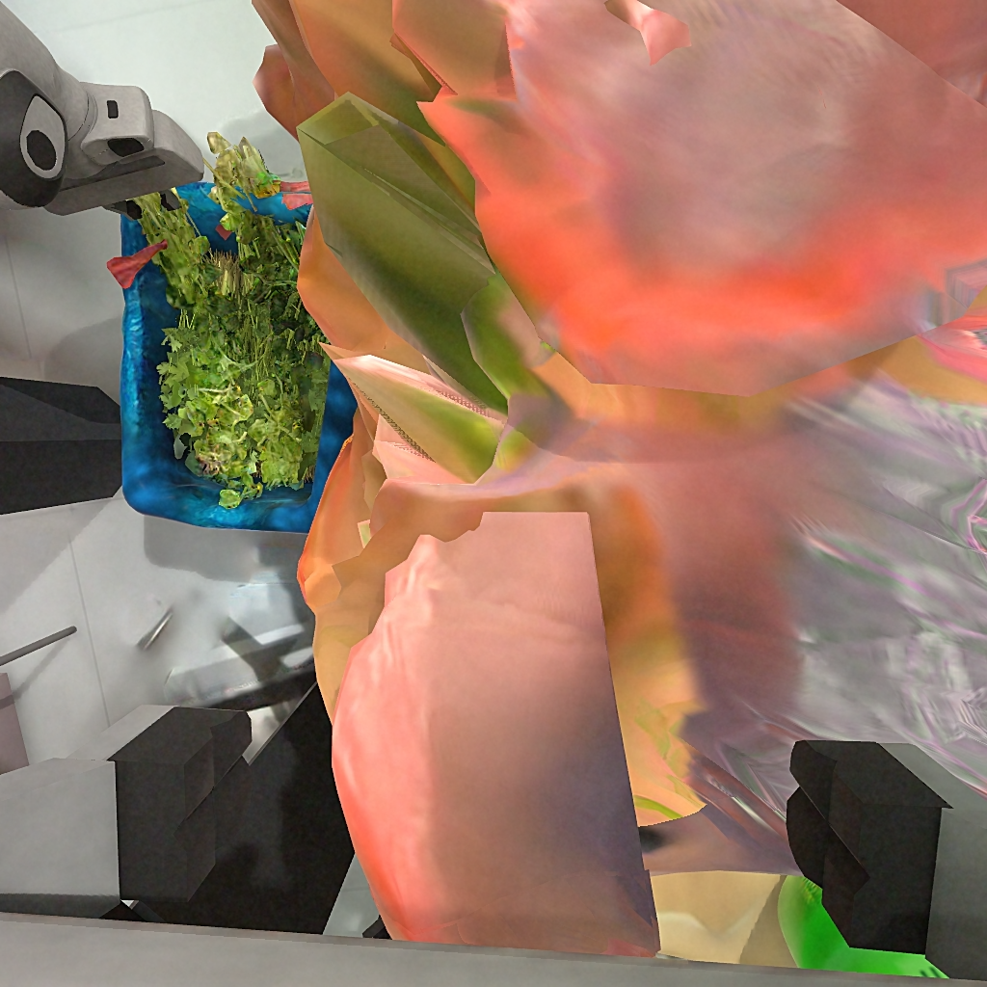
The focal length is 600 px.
How far apart are the fingertips and pixel (x=725, y=51), in centimeters?

13.2 cm.

Could you work out the full three-part move from my fingertips to pixel (x=792, y=156), in centimeters?

Right 5.3 cm, up 10.2 cm, forward 4.2 cm.

where's pixel (x=800, y=370) from the tool tip, lateral vertical and depth
Measure in centimeters.

Right 5.8 cm, up 6.1 cm, forward 4.5 cm.

